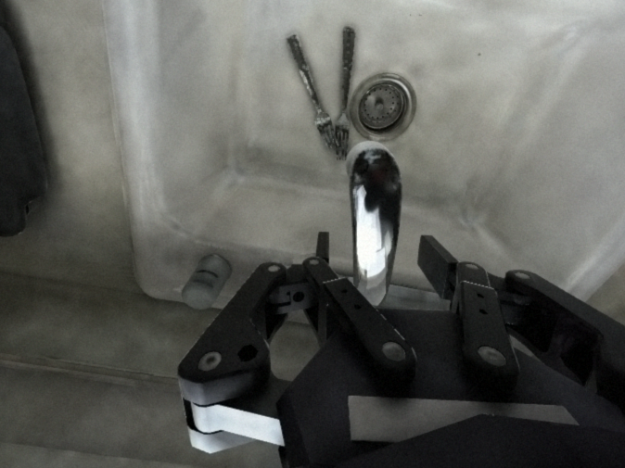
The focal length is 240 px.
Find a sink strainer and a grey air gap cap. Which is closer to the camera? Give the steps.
Sink strainer: pixel (376, 110), depth ≈ 46.7 cm
Grey air gap cap: pixel (213, 269), depth ≈ 30.6 cm
Comparison: 30.6 < 46.7
Answer: grey air gap cap
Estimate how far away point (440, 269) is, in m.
0.130
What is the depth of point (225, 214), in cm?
37.2
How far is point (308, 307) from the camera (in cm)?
11.5
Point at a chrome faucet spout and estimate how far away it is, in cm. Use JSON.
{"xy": [376, 259], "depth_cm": 14.4}
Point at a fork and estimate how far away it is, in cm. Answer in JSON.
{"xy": [322, 120], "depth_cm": 43.3}
